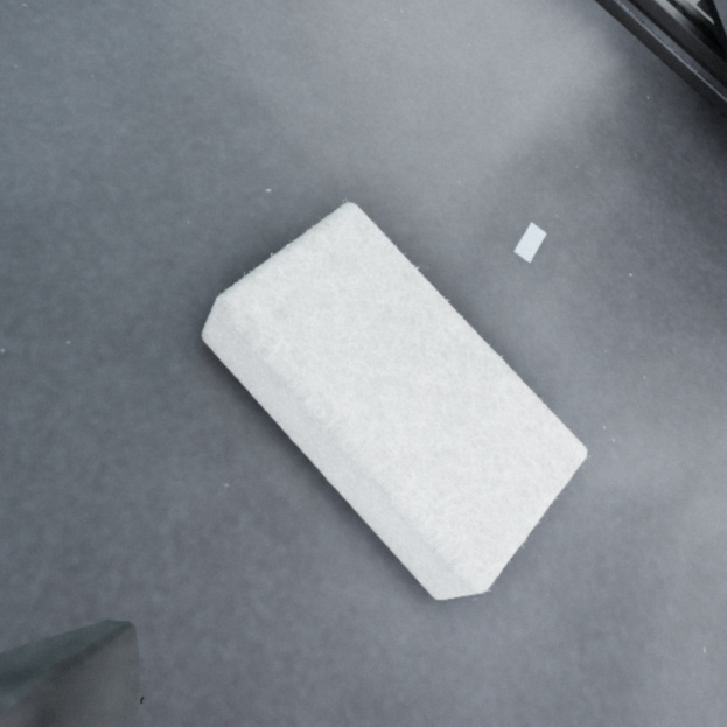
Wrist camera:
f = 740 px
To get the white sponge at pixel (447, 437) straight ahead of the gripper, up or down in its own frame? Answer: Down.
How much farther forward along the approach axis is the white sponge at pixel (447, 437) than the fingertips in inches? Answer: 4.7 inches.
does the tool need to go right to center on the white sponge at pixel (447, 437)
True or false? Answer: True.
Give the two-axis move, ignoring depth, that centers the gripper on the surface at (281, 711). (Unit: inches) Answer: 1.0 inches left, then 3.5 inches down.
